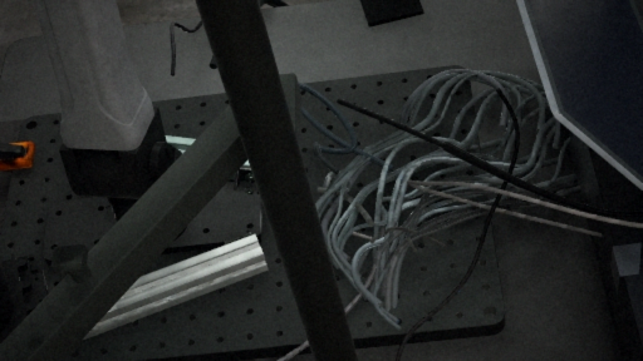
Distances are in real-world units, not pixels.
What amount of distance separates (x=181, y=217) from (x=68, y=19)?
1.049 feet

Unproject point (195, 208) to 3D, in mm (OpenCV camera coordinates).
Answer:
(-65, 15, 615)

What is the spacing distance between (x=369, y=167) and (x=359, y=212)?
0.054 meters

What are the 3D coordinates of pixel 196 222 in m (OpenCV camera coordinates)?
(-0.113, 0.038, 1.081)

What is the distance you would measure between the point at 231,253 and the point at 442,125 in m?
0.241

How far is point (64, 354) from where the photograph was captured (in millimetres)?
580

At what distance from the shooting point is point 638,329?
87.1 cm

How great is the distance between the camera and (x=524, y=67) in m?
1.185

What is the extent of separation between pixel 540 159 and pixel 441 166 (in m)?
0.090

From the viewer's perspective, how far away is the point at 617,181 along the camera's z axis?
37.82 inches

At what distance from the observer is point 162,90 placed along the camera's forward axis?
123.7cm

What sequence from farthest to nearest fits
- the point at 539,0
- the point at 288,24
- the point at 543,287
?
the point at 288,24 → the point at 543,287 → the point at 539,0

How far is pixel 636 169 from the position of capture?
2.488 ft

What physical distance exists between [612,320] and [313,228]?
1.391 ft

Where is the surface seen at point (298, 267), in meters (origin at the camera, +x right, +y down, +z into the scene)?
(-0.013, 0.049, 0.665)

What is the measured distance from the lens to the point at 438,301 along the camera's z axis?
1.002 metres

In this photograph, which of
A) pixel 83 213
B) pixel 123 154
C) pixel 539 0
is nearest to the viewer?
pixel 539 0

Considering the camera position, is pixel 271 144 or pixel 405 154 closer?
pixel 271 144

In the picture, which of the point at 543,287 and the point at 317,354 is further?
the point at 543,287

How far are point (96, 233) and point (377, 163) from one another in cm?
26.4

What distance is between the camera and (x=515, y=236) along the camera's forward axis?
3.459 feet

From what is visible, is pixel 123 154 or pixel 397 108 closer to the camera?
pixel 123 154

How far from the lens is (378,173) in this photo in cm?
110.2
